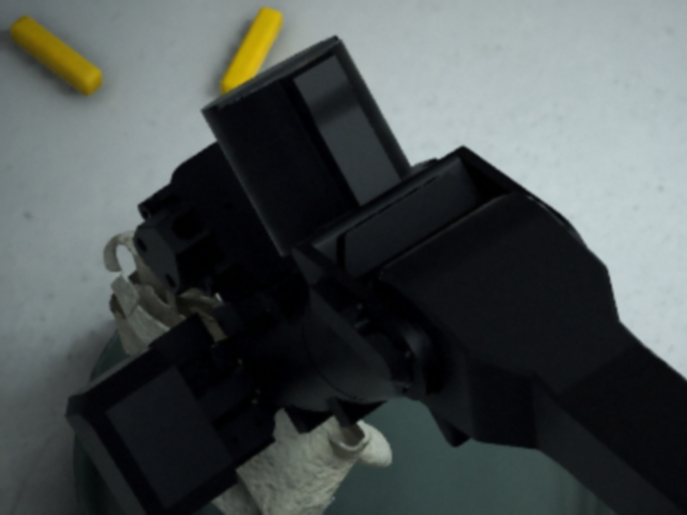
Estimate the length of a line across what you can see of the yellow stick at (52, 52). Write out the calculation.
Real size ≈ 5.4 cm
Edges: (12, 23), (98, 87)
Apparent size = √((98 - 12)² + (87 - 23)²) = 107 px
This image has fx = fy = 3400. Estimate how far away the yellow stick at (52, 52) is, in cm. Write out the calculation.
Depth = focal length · real size / apparent size = 3400 · 5.4 / 107 = 171.6 cm
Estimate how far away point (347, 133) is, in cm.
119.1
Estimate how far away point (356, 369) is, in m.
1.219
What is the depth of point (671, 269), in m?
1.585
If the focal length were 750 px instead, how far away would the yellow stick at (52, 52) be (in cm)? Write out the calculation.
Depth = focal length · real size / apparent size = 750 · 5.4 / 107 = 37.9 cm
